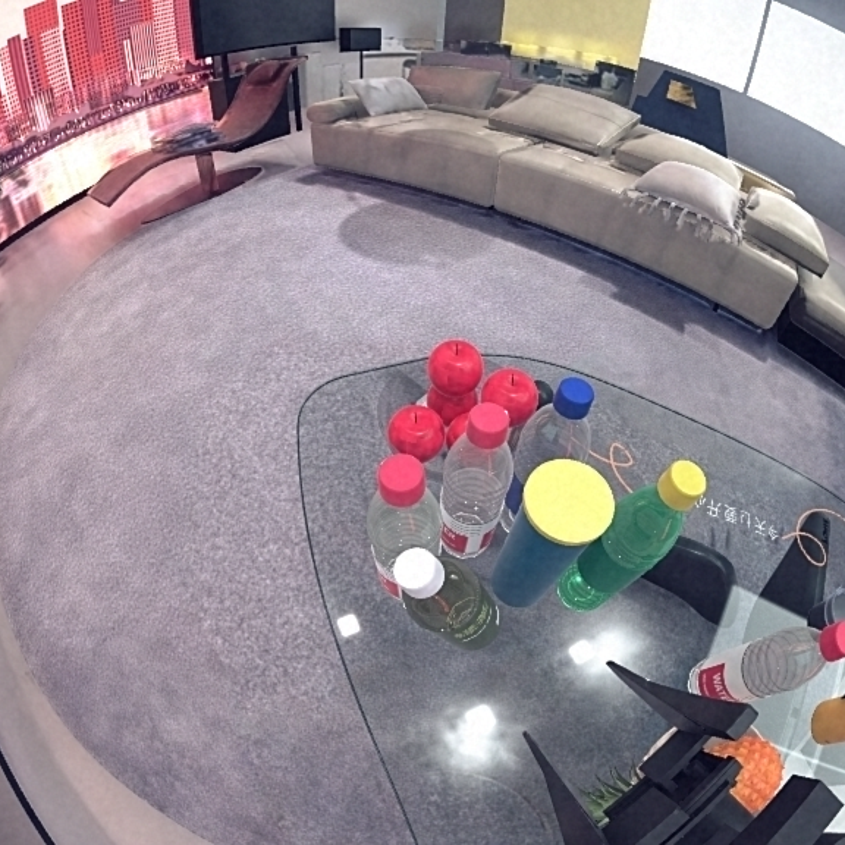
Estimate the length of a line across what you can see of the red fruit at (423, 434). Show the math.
Actual size: about 6.5 cm
Edges: (391, 418), (442, 444)
Size in the image = sqrt((442 - 391)^2 + (444 - 418)^2) = 57 px
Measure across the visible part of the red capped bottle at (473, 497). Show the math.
Actual size: about 5.8 cm
Edges: (441, 491), (504, 503)
Size in the image = sqrt((504 - 441)^2 + (503 - 491)^2) = 64 px
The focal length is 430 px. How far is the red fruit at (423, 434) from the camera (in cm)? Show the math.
Distance from the camera = focal length * actual size / size in the image = 430 * 6.5 / 57 = 49.0 cm
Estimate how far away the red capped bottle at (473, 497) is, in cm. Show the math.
Distance from the camera = focal length * actual size / size in the image = 430 * 5.8 / 64 = 39.0 cm
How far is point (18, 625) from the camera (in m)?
0.59
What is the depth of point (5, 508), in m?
0.77
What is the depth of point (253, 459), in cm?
97.1
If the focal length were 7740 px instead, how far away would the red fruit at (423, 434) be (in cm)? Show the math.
Distance from the camera = focal length * actual size / size in the image = 7740 * 6.5 / 57 = 882.6 cm
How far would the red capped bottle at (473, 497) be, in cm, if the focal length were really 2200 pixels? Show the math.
Distance from the camera = focal length * actual size / size in the image = 2200 * 5.8 / 64 = 199.4 cm
